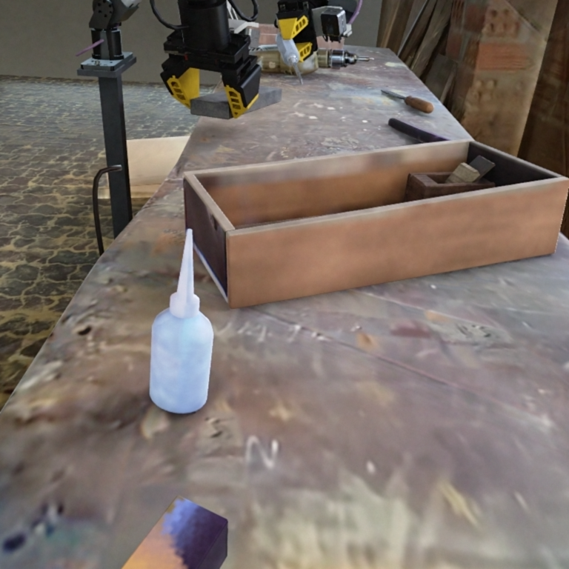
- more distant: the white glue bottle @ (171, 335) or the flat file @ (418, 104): flat file
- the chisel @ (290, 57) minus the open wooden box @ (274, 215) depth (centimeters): 42.9
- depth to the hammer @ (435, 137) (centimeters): 84.1
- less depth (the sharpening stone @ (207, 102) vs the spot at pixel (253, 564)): spot at pixel (253, 564)
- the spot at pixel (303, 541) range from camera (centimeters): 26.9
